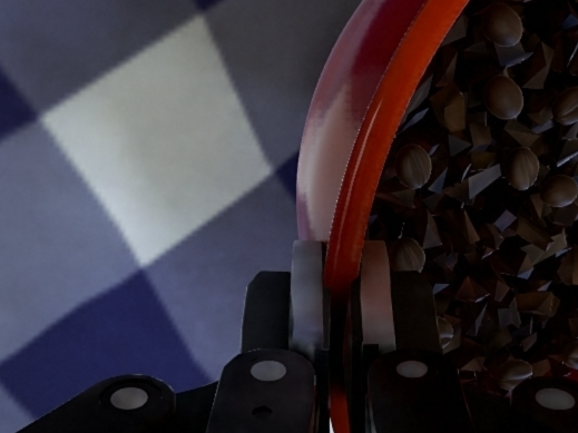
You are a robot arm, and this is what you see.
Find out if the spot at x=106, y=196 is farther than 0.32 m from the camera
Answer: No.
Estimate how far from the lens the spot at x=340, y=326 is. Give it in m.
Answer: 0.159 m.
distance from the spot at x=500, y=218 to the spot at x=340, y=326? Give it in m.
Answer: 0.071 m.
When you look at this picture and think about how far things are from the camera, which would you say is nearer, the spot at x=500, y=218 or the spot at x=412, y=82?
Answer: The spot at x=412, y=82.
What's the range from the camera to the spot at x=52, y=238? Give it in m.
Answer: 0.221 m.
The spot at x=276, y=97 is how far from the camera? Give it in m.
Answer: 0.232 m.
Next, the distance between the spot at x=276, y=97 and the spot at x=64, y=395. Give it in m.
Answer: 0.086 m.
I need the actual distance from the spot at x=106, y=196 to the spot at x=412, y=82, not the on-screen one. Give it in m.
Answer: 0.097 m.
